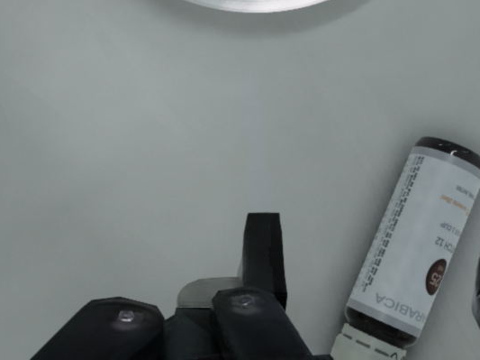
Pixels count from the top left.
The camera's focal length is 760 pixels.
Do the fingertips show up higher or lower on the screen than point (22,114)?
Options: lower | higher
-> lower
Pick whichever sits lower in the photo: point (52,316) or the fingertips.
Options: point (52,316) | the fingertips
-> point (52,316)
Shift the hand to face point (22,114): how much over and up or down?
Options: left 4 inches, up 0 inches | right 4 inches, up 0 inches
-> left 4 inches, up 0 inches
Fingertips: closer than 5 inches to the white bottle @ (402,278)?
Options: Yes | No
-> Yes
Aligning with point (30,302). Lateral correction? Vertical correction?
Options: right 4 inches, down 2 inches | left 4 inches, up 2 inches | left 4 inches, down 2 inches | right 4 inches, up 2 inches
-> left 4 inches, down 2 inches
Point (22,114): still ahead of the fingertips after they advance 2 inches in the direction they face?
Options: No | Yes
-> Yes
